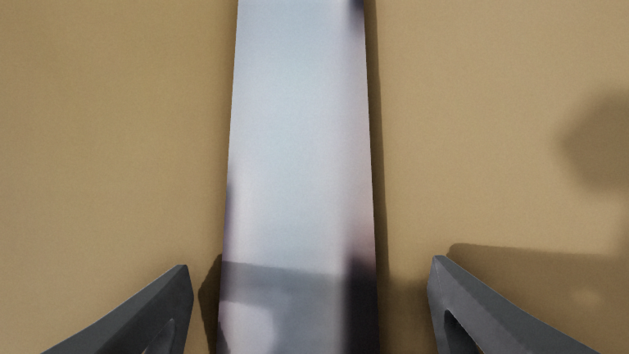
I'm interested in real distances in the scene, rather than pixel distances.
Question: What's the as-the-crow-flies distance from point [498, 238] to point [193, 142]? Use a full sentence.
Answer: As the crow flies, point [498, 238] to point [193, 142] is 4.0 inches.

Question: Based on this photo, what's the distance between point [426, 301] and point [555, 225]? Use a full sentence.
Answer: The distance of point [426, 301] from point [555, 225] is about 1.9 inches.

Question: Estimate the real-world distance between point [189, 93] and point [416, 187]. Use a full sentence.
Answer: The real-world distance between point [189, 93] and point [416, 187] is approximately 3.2 inches.

